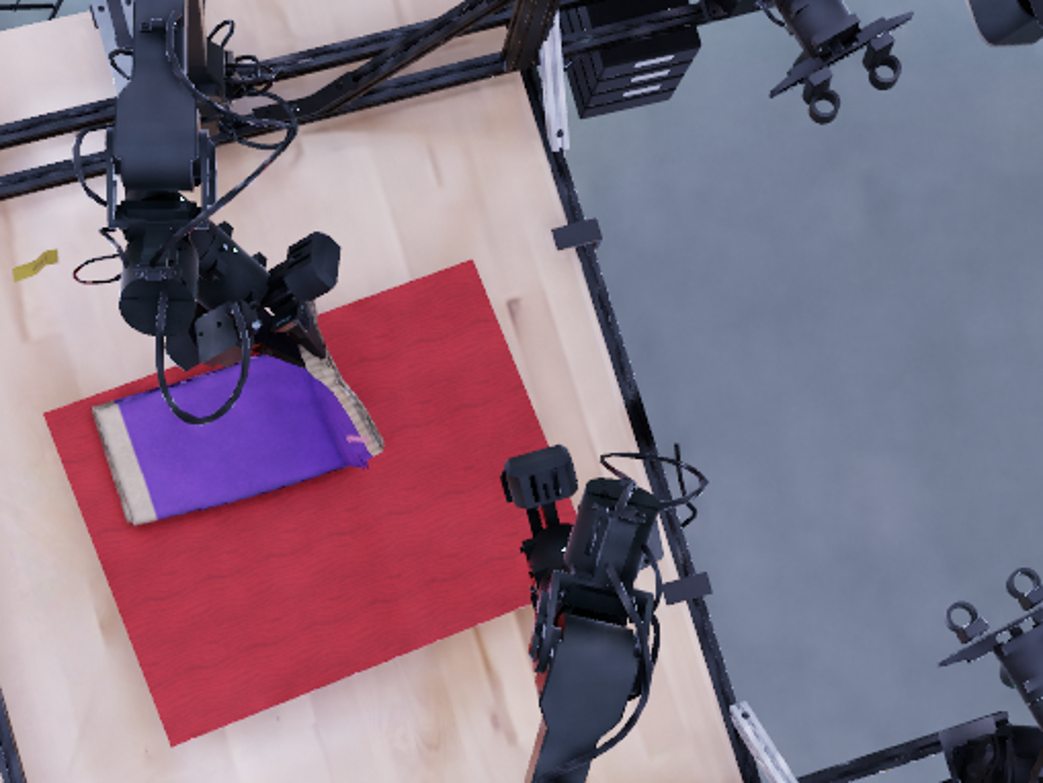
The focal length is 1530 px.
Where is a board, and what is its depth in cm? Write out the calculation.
Location: (328, 552)
Edges: (106, 580), (536, 415)
Size in pixels = sqrt((536 - 106)^2 + (580 - 415)^2) = 461 px
True size ≈ 47.0 cm
Distance from the camera = focal length * true size / size in pixels = 1530 * 47.0 / 461 = 156.0 cm
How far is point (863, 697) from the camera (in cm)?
254.6
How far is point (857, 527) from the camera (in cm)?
257.9
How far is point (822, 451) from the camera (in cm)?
258.7
